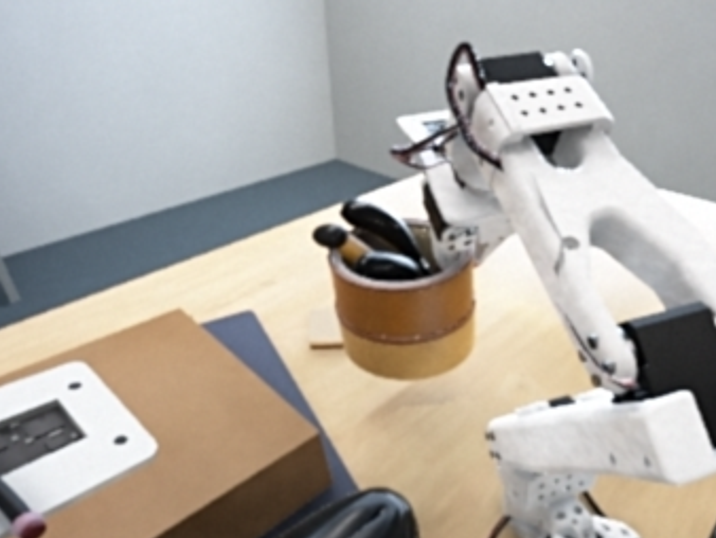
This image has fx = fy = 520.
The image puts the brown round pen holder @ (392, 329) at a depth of 13 inches.
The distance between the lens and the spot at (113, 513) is 12 inches.
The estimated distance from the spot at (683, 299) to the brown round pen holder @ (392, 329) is 8 inches.
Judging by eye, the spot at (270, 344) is 20 inches from the camera.
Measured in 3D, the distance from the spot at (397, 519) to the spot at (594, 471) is 5 inches.
